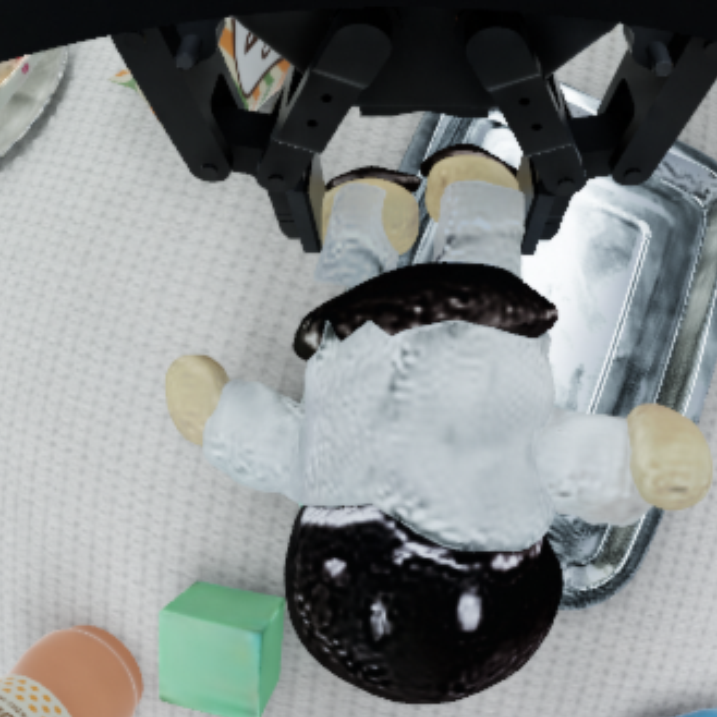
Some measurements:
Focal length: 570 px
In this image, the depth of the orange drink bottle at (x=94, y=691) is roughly 23.1 centimetres.
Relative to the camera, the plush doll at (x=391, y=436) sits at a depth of 13.8 centimetres.
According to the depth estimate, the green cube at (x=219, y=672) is 22.4 centimetres from the camera.
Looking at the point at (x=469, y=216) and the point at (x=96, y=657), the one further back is the point at (x=96, y=657).
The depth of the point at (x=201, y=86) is 12.5 centimetres.
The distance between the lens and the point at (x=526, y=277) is 27.8 centimetres.
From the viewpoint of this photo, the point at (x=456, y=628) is 13.5 centimetres away.
